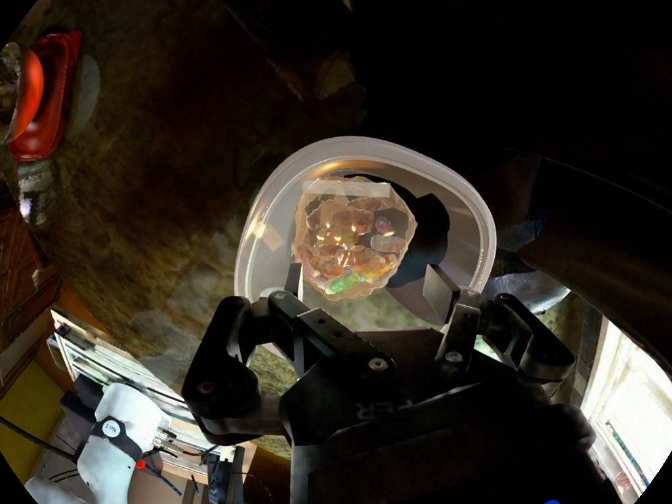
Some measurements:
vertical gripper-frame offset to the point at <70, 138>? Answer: 12.9 cm up.
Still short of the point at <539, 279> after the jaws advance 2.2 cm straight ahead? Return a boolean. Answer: False
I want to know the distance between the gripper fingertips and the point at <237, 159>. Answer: ~13.9 cm.
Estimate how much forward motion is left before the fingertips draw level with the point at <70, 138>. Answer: ~6.8 cm.
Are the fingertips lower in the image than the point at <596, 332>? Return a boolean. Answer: False.
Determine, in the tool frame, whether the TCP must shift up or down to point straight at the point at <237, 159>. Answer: Up.
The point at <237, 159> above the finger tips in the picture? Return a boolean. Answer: True.
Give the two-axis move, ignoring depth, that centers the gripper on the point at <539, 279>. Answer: 17.6 cm right and 2.4 cm down.
